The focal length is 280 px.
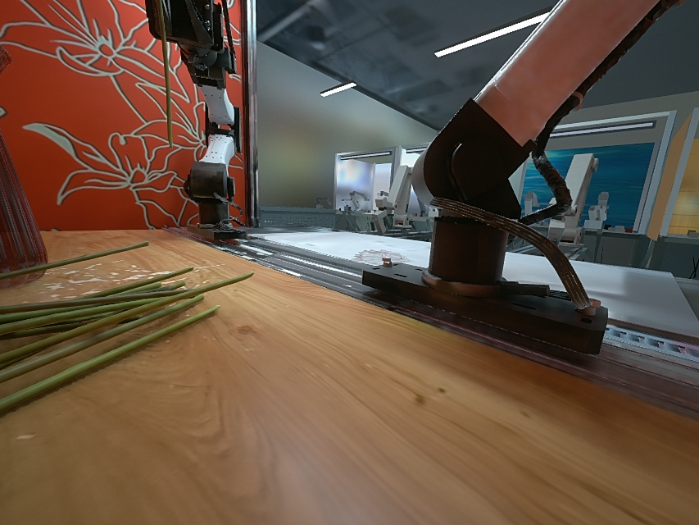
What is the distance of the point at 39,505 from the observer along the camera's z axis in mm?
84

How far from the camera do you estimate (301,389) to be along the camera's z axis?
0.464ft

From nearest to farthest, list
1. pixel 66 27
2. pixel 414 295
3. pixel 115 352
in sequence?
pixel 115 352 → pixel 414 295 → pixel 66 27

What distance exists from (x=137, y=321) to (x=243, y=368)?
0.089 meters

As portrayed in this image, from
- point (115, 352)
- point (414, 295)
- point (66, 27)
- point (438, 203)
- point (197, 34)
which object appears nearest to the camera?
point (115, 352)

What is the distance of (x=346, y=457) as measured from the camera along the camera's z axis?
10.4cm

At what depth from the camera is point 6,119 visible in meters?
0.623

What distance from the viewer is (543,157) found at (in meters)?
0.238

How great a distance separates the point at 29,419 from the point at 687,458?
0.887 ft

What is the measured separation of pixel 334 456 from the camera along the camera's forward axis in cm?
10.4

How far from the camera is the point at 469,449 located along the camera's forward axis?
0.110 m

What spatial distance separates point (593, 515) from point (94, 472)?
166 millimetres

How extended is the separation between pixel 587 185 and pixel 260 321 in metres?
0.945

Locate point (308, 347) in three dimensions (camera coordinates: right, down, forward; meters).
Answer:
(-0.027, 0.057, 0.183)

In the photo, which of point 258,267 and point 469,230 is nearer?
point 469,230

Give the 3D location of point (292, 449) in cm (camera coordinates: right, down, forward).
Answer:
(-2.2, 7.3, 10.7)

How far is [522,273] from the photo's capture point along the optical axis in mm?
438

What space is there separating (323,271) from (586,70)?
0.333m

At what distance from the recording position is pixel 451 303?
9.07 inches

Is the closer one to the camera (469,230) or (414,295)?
(469,230)

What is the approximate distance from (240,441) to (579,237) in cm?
95.8

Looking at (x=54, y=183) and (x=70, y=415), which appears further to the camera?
(x=54, y=183)

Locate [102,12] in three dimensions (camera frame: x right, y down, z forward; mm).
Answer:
(-609, -616, 695)
